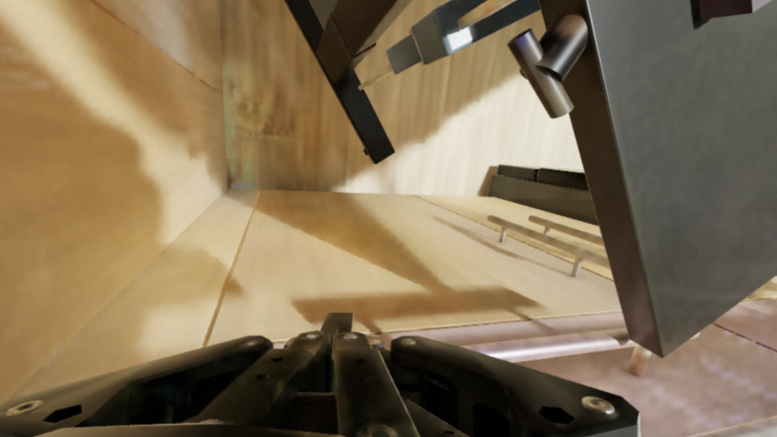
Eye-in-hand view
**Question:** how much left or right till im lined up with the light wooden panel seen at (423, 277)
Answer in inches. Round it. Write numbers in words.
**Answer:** right by three inches

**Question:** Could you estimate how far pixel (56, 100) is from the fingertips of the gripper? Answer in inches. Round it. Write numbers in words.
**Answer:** nine inches

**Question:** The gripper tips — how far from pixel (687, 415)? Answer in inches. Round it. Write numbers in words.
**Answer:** eight inches

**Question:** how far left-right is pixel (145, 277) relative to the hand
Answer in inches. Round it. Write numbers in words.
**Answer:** left by eight inches

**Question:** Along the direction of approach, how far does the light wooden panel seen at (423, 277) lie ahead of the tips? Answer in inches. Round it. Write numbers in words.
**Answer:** seven inches

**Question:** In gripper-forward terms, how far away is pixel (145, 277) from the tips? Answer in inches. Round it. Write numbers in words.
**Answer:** six inches

